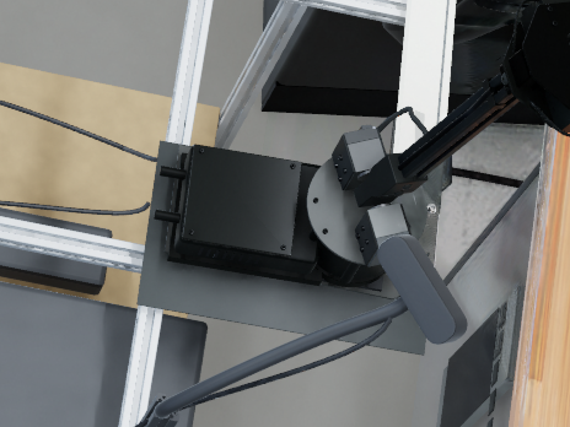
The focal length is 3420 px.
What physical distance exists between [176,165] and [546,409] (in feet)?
1.252

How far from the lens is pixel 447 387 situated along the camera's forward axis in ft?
10.805

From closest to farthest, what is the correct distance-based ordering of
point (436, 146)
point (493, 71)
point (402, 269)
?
point (402, 269)
point (436, 146)
point (493, 71)

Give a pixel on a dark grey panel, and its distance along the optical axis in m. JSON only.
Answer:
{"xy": [463, 399], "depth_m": 3.208}

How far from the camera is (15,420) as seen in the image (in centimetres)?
292.5

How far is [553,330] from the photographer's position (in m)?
2.978

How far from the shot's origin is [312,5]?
3065 mm

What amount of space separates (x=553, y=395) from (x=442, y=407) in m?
0.348

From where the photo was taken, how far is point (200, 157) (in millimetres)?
2892

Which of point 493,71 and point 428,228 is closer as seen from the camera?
point 428,228

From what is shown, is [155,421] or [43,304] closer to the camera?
[155,421]

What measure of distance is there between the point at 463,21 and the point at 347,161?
45.5cm

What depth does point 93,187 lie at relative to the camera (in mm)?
3327

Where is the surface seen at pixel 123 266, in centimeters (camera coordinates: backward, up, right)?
(-294.9, -4.6, -13.9)

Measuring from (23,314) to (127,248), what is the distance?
10.8 cm

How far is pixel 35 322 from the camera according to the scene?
2.956m

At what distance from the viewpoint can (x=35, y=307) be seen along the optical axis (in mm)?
2960

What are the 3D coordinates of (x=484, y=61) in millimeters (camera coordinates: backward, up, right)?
(-3452, 153, 201)
